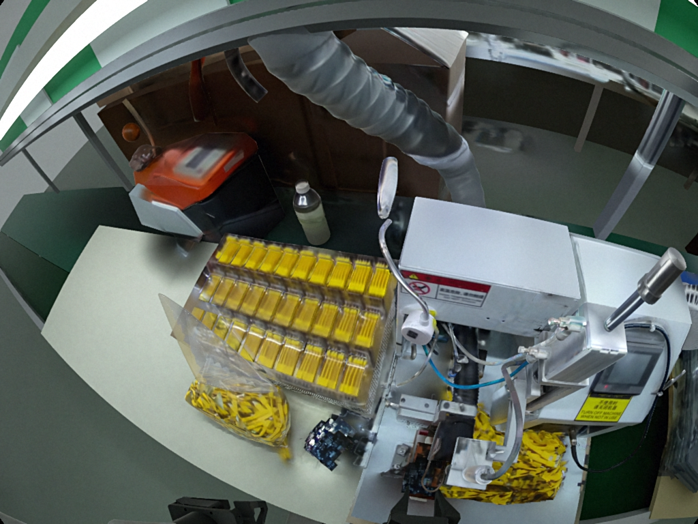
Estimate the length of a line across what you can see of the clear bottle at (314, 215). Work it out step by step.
Physical size: about 6.2 cm
Edge pixels: (299, 220), (324, 212)
Size in the image = sqrt((324 - 299)^2 + (220 - 212)^2) = 26 px
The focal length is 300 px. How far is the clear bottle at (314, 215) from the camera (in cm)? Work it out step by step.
Depth = focal length * physical size / size in the image = 300 * 6.2 / 26 = 71.5 cm
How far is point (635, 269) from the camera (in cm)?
24.6
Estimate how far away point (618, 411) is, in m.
0.241
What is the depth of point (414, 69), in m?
0.508
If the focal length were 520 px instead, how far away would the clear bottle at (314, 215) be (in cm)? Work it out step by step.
Depth = focal length * physical size / size in the image = 520 * 6.2 / 26 = 124.0 cm
